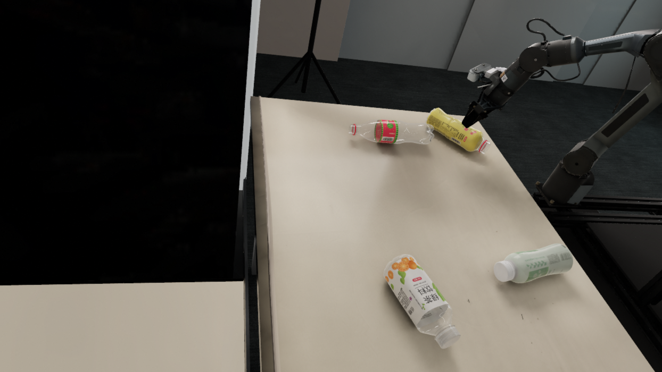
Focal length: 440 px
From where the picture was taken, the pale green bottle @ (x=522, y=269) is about 0.872 m away.
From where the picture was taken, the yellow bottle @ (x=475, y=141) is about 1.213 m away.
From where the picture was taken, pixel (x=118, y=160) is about 1.236 m away.
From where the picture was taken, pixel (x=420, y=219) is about 1.003 m away.
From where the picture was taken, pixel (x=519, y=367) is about 0.766 m away.
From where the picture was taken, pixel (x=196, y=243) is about 1.515 m away.
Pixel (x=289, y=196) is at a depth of 0.980 m.
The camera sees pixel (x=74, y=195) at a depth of 1.295 m.
